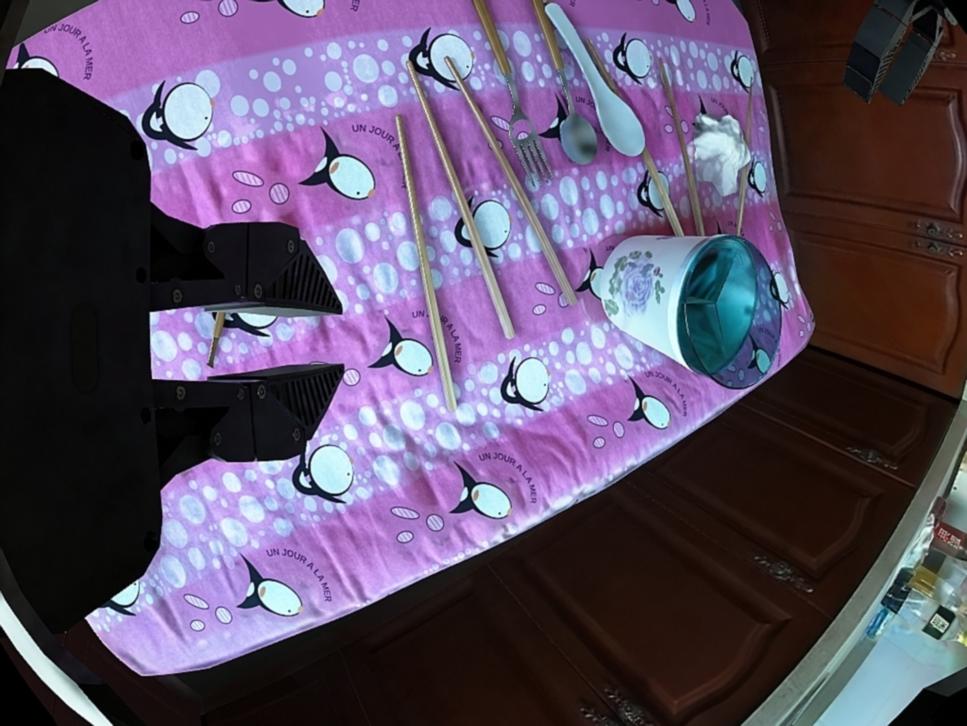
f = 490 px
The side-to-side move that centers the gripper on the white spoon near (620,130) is 18 cm right.
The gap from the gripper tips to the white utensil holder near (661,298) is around 28 cm.
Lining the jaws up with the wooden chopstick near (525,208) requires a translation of 9 cm right and 11 cm up.
